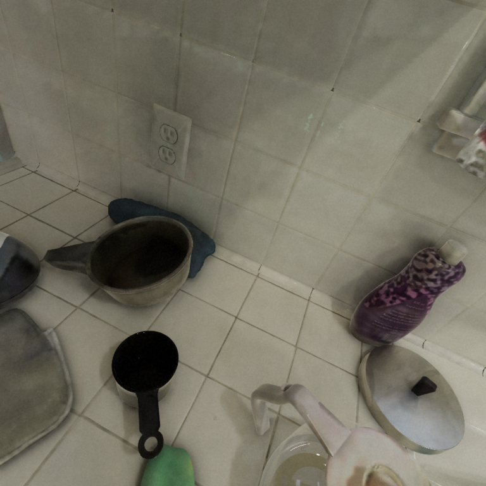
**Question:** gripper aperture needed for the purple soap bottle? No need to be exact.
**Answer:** 8 cm.

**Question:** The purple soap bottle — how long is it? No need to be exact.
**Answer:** 23 cm.

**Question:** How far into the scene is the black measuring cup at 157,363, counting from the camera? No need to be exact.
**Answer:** 41 cm.

